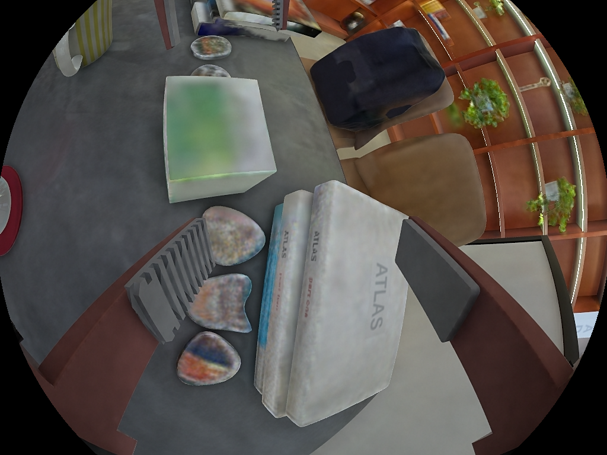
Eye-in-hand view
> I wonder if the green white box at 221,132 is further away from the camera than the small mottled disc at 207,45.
No.
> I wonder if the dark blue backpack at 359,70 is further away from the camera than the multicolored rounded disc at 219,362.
Yes.
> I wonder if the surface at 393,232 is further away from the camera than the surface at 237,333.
Yes.
